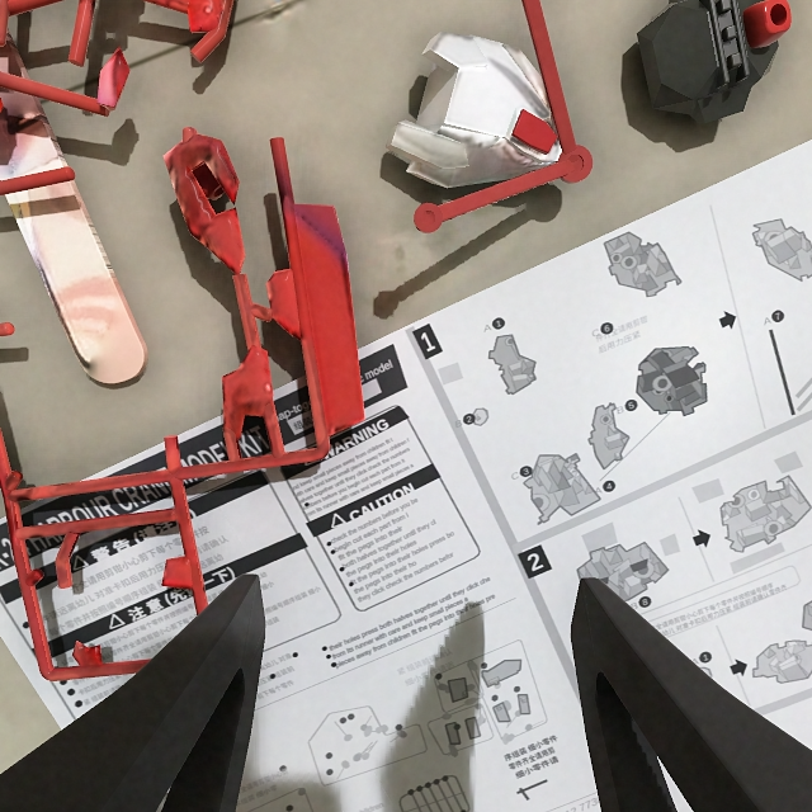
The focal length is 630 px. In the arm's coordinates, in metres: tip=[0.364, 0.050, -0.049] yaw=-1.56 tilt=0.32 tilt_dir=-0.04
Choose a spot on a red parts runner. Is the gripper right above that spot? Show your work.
Red parts runner: pixel (310, 282)
Going straight down, the gripper lands at: (412, 515)
Gap right in the image ≈ -0.021 m
Gap up in the image ≈ 0.054 m
Image right, in the arm's axes = (cos(yaw), sin(yaw)) = (cos(-1.56), sin(-1.56)) = (0.011, -1.000)
Image up, in the arm's axes = (-sin(yaw), cos(yaw)) = (1.000, 0.011)
Move = gap right × image right + gap up × image up = -0.021 × (0.011, -1.000) + 0.054 × (1.000, 0.011) = (0.054, 0.022) m
Target = tip + move = (0.364, 0.050) + (0.054, 0.022) = (0.418, 0.072) m
Distance to move = √(0.054² + 0.022²) = 0.058 m
Lined up (within 0.02 m)? 0.058 ≥ 0.02, so no
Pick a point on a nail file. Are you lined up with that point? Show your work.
Nail file: pixel (71, 270)
Going straight down, the gripper lands at: (412, 515)
Gap right in the image ≈ -0.074 m
Gap up in the image ≈ 0.057 m
Image right, in the arm's axes = (cos(yaw), sin(yaw)) = (cos(-1.56), sin(-1.56)) = (0.011, -1.000)
Image up, in the arm's axes = (-sin(yaw), cos(yaw)) = (1.000, 0.011)
Move = gap right × image right + gap up × image up = -0.074 × (0.011, -1.000) + 0.057 × (1.000, 0.011) = (0.056, 0.075) m
Target = tip + move = (0.364, 0.050) + (0.056, 0.075) = (0.420, 0.125) m
Distance to move = √(0.056² + 0.075²) = 0.094 m
Lined up (within 0.02 m)? 0.094 ≥ 0.02, so no
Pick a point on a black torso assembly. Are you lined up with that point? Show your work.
Black torso assembly: pixel (721, 57)
Going straight down, the gripper lands at: (412, 515)
Gap right in the image ≈ 0.058 m
Gap up in the image ≈ 0.097 m
Image right, in the arm's axes = (cos(yaw), sin(yaw)) = (cos(-1.56), sin(-1.56)) = (0.011, -1.000)
Image up, in the arm's axes = (-sin(yaw), cos(yaw)) = (1.000, 0.011)
Move = gap right × image right + gap up × image up = 0.058 × (0.011, -1.000) + 0.097 × (1.000, 0.011) = (0.098, -0.057) m
Target = tip + move = (0.364, 0.050) + (0.098, -0.057) = (0.462, -0.007) m
Distance to move = √(0.098² + (-0.057)²) = 0.113 m
Lined up (within 0.02 m)? 0.113 ≥ 0.02, so no
